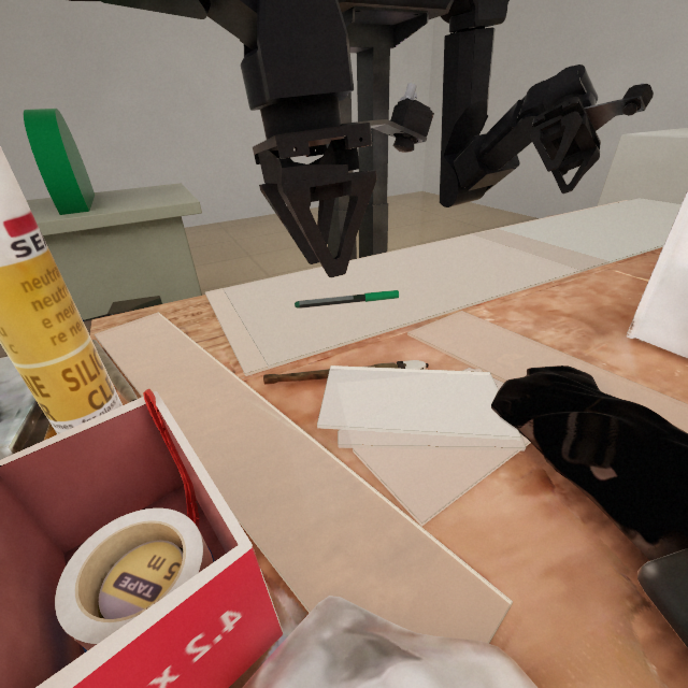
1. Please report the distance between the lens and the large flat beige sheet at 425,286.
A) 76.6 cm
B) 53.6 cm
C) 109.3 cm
B
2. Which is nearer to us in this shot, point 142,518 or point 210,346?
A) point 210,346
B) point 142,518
B
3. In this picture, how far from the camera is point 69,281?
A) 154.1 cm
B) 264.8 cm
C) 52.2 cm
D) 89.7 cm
A
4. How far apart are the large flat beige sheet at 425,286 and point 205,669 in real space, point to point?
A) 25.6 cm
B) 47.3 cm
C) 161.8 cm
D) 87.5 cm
B
